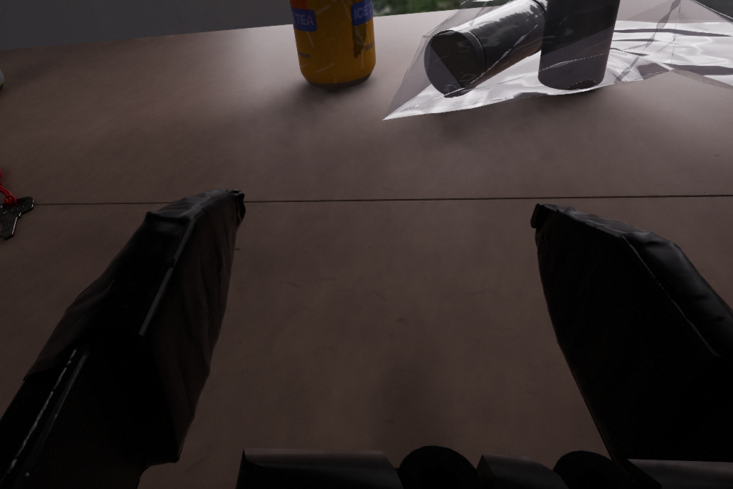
**Question:** how much distance between gripper fingers and the yellow drink can at pixel (346,6)
**Answer:** About 12.4in.

**Question:** How far ahead of the fingertips, along the approach axis, is the red keychain at pixel (8,227)?
**Answer:** Around 5.6in forward.

**Question:** How far away from the viewer does point (293,197) sit?
**Answer:** About 11.2in from the camera.

**Question:** Current distance from fingertips to point (597,102)?
**Answer:** Close to 11.7in.

